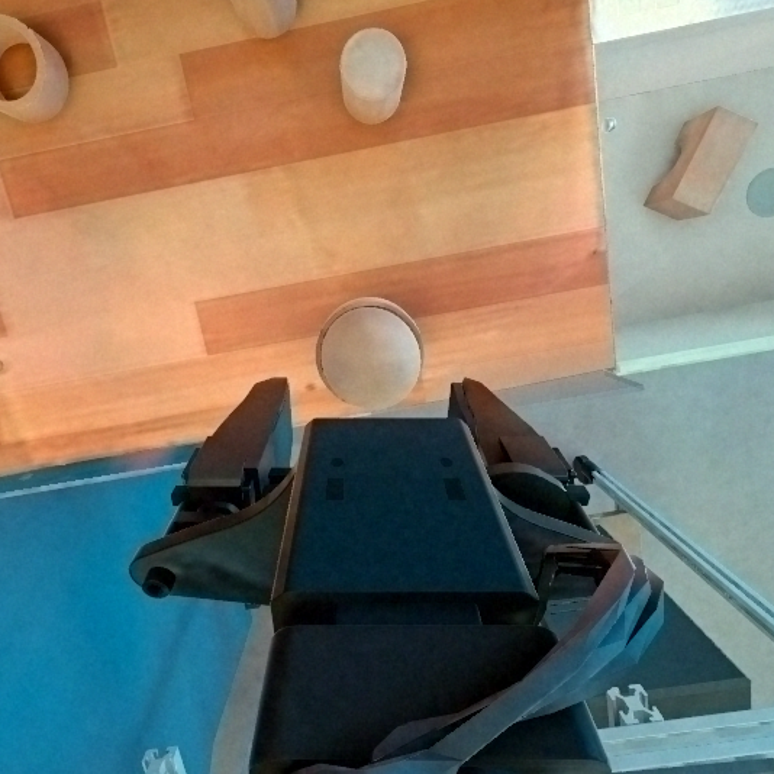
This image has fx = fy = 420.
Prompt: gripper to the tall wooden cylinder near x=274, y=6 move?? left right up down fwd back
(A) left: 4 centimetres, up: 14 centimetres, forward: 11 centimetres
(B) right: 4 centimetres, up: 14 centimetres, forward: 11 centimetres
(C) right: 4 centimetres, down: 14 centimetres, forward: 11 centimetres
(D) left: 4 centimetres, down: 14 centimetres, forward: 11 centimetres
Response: A

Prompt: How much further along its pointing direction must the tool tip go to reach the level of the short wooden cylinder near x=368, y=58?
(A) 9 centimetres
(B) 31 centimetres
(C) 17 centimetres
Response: A

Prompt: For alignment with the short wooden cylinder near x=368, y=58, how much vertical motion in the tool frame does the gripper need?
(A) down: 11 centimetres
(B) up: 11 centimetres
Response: B

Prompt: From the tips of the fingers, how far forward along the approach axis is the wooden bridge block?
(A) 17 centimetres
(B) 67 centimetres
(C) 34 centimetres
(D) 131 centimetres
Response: A

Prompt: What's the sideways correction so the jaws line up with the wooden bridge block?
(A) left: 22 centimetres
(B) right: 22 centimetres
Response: B

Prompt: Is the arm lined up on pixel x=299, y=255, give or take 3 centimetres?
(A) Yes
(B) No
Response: B

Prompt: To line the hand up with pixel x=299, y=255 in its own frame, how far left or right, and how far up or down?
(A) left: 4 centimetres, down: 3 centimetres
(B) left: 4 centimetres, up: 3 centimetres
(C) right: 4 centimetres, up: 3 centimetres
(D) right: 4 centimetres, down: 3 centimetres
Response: B

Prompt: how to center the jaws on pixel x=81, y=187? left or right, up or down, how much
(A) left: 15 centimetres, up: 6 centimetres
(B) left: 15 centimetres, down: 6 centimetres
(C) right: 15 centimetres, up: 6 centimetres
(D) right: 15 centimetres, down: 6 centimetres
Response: A

